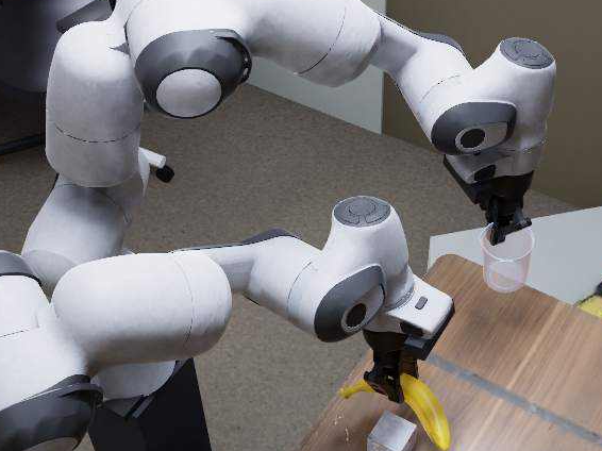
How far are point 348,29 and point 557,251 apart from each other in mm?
1487

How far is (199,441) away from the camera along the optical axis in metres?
1.670

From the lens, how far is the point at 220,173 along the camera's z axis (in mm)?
3092

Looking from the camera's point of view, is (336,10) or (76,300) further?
(336,10)

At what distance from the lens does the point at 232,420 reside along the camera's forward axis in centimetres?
244.1

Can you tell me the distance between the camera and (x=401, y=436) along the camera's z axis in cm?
133.9

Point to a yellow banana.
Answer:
[412, 394]

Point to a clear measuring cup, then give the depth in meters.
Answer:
(502, 265), 1.395 meters

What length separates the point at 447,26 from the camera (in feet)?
9.095

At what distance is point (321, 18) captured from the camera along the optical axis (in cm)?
102.1

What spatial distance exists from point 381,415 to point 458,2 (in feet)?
5.253

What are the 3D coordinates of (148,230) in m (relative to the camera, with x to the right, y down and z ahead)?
(-0.468, 0.015, 2.926)

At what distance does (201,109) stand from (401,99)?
2122mm

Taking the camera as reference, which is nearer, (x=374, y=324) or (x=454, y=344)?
(x=374, y=324)

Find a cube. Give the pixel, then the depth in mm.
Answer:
(399,439), 1335 mm

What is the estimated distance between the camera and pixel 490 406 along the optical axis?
4.681 feet

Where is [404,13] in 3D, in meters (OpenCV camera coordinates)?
(0.306, -0.626, 2.830)

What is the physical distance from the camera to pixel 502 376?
1465mm

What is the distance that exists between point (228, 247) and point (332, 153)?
2.033 metres

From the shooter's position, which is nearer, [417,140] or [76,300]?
[76,300]
